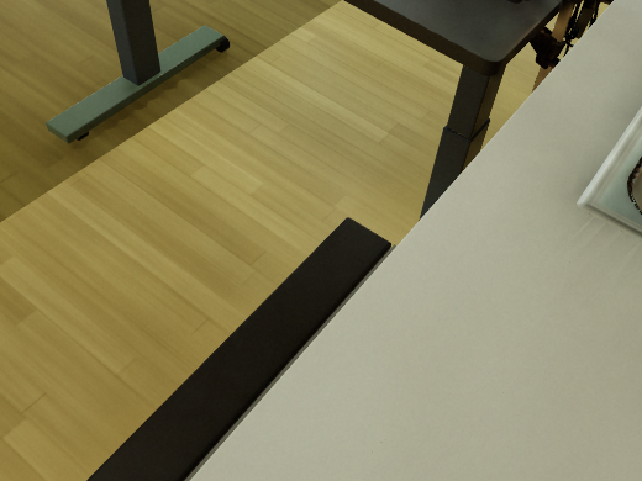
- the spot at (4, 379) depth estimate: 1434mm
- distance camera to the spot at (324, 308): 581mm
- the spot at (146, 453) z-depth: 498mm
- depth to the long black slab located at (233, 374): 539mm
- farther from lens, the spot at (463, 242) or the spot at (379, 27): the spot at (379, 27)
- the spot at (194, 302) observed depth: 1571mm
